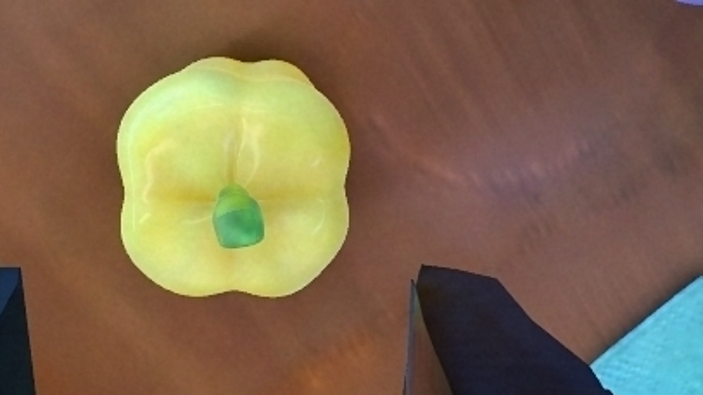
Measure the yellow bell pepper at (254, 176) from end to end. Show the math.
Physical span ≈ 4.3 cm
Endpoints: (122, 176), (345, 176)
Span in the image = 345 - 122 = 223 px
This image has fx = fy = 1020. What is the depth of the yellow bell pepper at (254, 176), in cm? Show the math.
Depth = focal length · physical span / span in the image = 1020 · 4.3 / 223 = 19.7 cm
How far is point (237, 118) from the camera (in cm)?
18.9
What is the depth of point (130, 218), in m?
0.197
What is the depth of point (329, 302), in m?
0.259
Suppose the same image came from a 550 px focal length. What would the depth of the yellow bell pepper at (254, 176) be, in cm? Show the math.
Depth = focal length · physical span / span in the image = 550 · 4.3 / 223 = 10.6 cm
